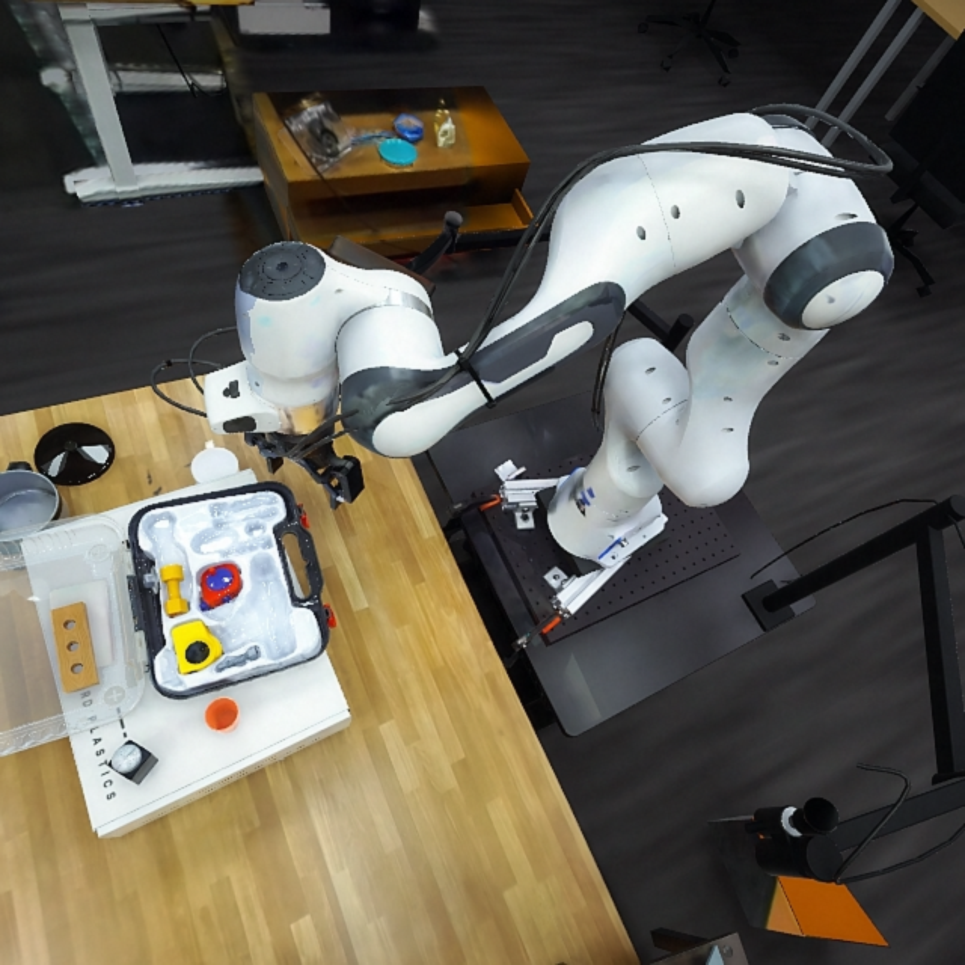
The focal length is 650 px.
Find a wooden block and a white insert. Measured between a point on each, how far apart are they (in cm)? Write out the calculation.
Wooden block: pixel (64, 617), depth ≈ 87.0 cm
White insert: pixel (169, 540), depth ≈ 92.9 cm
Offset across the image ≈ 14.9 cm
Depth offset = 92.9 − 87.0 = 5.9 cm
Straight-line distance = √(offset across the image² + depth offset²) = √(14.9² + 5.9²) = 16.0 cm
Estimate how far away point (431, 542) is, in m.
1.180
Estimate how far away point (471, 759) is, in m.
1.019
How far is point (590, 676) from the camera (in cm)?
112.4
